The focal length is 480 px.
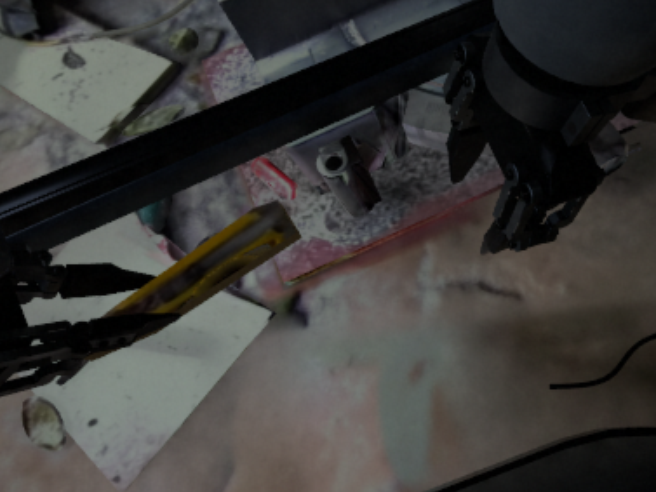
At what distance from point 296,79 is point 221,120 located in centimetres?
6.9

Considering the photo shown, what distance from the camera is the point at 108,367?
1.739ft

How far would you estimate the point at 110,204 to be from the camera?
1.459 feet

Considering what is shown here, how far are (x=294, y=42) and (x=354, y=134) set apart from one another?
110 millimetres

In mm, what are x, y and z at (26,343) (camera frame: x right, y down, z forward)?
(-152, 52, 303)

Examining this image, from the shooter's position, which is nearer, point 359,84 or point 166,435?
point 359,84

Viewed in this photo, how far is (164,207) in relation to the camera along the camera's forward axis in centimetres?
56.0

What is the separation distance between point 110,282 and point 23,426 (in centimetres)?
26.0

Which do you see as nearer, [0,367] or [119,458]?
[0,367]

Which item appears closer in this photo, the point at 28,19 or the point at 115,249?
the point at 115,249

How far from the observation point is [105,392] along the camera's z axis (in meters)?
0.522

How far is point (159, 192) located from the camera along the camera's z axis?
0.447 m

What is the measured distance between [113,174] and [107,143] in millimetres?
235

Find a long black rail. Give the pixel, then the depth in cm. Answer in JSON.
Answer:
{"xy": [270, 106], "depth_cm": 40.6}

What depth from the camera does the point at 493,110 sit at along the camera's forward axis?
0.695 feet

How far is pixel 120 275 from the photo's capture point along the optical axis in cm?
36.9

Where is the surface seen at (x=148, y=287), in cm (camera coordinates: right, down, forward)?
(-12.0, 3.0, 38.7)

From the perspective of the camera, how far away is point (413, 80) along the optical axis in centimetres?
40.5
